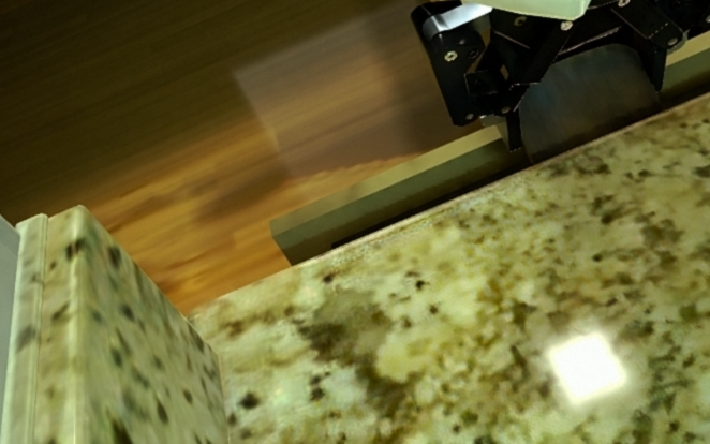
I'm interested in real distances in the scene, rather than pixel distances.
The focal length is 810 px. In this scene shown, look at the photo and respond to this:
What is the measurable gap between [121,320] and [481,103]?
7.65 inches

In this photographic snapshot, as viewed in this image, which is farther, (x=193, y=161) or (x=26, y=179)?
(x=26, y=179)

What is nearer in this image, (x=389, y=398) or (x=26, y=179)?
(x=389, y=398)

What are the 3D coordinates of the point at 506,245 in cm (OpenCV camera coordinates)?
(6.1, 0.9, 32.3)

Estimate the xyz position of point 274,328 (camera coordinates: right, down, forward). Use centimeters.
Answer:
(-3.3, 4.4, 33.7)

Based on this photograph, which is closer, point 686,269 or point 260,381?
point 686,269

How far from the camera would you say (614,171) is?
0.328 metres

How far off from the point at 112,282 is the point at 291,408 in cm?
8.7

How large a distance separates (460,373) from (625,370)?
0.193 feet

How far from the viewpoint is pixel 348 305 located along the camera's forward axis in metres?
0.332

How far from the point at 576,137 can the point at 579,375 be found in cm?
16.2

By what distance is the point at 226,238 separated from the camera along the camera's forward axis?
1.728 meters

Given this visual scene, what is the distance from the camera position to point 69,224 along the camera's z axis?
10.33 inches

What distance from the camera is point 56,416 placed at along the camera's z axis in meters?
0.213

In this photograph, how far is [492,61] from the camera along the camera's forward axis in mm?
378

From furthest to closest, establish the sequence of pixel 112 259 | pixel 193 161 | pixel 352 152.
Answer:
pixel 193 161, pixel 352 152, pixel 112 259

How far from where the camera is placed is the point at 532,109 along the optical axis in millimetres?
405

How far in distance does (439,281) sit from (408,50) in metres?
1.663

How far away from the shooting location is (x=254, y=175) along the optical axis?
182.8 cm

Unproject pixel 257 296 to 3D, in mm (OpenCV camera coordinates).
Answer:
(-42, 32, 352)

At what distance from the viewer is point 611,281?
295 millimetres

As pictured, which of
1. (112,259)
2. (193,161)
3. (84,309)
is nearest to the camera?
(84,309)

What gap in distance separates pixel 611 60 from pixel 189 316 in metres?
0.241
